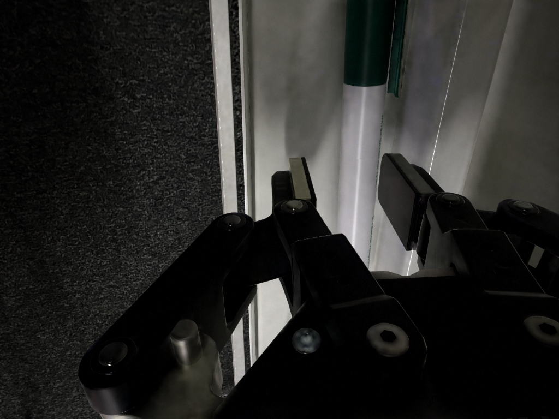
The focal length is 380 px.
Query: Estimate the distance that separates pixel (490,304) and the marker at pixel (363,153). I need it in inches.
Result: 4.0 inches
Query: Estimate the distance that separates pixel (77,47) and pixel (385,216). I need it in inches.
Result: 27.2 inches
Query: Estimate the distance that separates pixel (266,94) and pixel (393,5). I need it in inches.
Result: 2.2 inches
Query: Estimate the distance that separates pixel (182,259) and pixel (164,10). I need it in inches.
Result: 28.7 inches
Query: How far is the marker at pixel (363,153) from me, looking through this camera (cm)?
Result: 16.1 centimeters
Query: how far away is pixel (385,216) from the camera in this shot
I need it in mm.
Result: 199 millimeters
